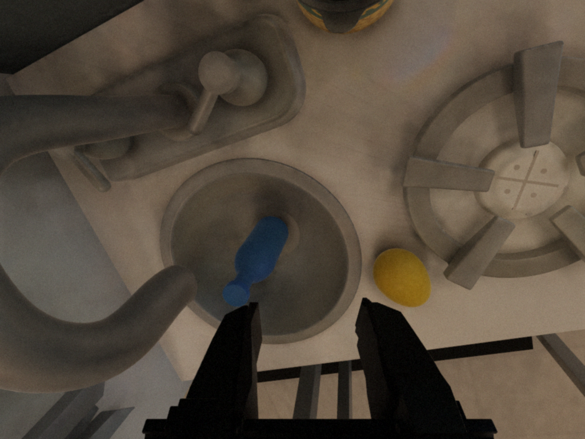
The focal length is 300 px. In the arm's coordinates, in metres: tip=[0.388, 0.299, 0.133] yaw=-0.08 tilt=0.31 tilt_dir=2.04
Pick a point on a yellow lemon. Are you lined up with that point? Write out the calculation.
Yellow lemon: at (400, 270)
Where the gripper would land: (327, 212)
Error right in the picture ~ 0.049 m
Error up in the picture ~ -0.017 m
Picture right, in the arm's axes = (cos(yaw), sin(yaw)) = (cos(-0.08), sin(-0.08)) = (0.997, -0.080)
Picture up, in the arm's axes = (-sin(yaw), cos(yaw)) = (0.080, 0.997)
Move = error right * picture right + error up * picture up = 0.049 * (0.997, -0.080) + (-0.017) * (0.080, 0.997) = (0.047, -0.021) m
Goal = tip + move = (0.388, 0.299) + (0.047, -0.021) = (0.435, 0.278) m
Length of the move = sqrt(0.047**2 + (-0.021)**2) = 0.051 m
Lined up (within 0.02 m)? 0.051 >= 0.02, so no
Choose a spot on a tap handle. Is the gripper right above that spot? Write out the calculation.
Tap handle: at (226, 74)
Where the gripper would land: (327, 212)
Error right in the picture ~ -0.043 m
Error up in the picture ~ 0.092 m
Picture right, in the arm's axes = (cos(yaw), sin(yaw)) = (cos(-0.08), sin(-0.08)) = (0.997, -0.080)
Picture up, in the arm's axes = (-sin(yaw), cos(yaw)) = (0.080, 0.997)
Move = error right * picture right + error up * picture up = -0.043 * (0.997, -0.080) + 0.092 * (0.080, 0.997) = (-0.036, 0.095) m
Goal = tip + move = (0.388, 0.299) + (-0.036, 0.095) = (0.352, 0.394) m
Length of the move = sqrt((-0.036)**2 + 0.095**2) = 0.102 m
Lined up (within 0.02 m)? 0.102 >= 0.02, so no
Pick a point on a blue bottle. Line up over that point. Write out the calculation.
Blue bottle: at (261, 246)
Where the gripper would land: (327, 212)
Error right in the picture ~ -0.047 m
Error up in the picture ~ -0.021 m
Picture right, in the arm's axes = (cos(yaw), sin(yaw)) = (cos(-0.08), sin(-0.08)) = (0.997, -0.080)
Picture up, in the arm's axes = (-sin(yaw), cos(yaw)) = (0.080, 0.997)
Move = error right * picture right + error up * picture up = -0.047 * (0.997, -0.080) + (-0.021) * (0.080, 0.997) = (-0.049, -0.017) m
Goal = tip + move = (0.388, 0.299) + (-0.049, -0.017) = (0.339, 0.282) m
Length of the move = sqrt((-0.049)**2 + (-0.017)**2) = 0.052 m
Already lined up (within 0.02 m)? 0.052 >= 0.02, so no
